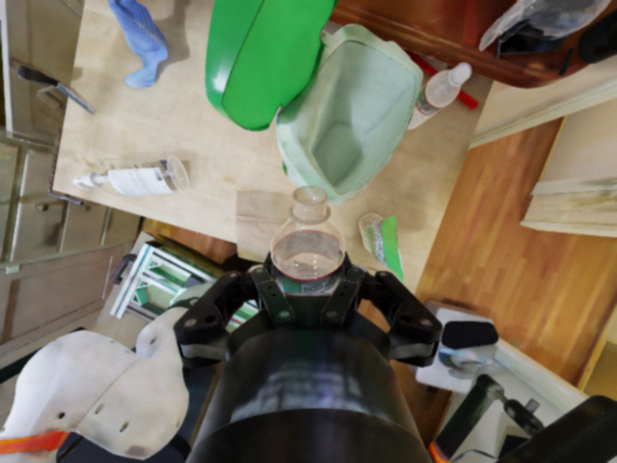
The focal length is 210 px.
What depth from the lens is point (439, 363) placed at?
144.6 cm

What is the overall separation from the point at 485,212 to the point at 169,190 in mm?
1885

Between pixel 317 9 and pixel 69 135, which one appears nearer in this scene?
pixel 317 9

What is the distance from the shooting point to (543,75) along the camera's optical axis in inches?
16.45

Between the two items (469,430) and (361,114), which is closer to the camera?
(469,430)

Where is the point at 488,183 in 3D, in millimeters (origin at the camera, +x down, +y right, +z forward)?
(-336, 1266, 1481)

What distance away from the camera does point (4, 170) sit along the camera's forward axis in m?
0.75

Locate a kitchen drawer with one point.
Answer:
[31,216]

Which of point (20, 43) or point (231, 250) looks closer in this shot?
point (20, 43)

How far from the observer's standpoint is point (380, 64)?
36.7 cm

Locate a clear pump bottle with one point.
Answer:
(130, 176)

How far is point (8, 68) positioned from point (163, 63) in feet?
1.85

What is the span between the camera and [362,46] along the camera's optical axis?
1.124 feet

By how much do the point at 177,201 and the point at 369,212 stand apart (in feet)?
1.74

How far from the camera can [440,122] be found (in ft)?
1.86

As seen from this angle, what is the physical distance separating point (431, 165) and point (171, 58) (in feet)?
2.42

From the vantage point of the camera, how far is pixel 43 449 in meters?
0.27

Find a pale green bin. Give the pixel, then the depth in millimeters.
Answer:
[342,97], 480 millimeters

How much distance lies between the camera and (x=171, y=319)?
0.48 m

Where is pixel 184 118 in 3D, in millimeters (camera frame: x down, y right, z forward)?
(-298, -326, 554)
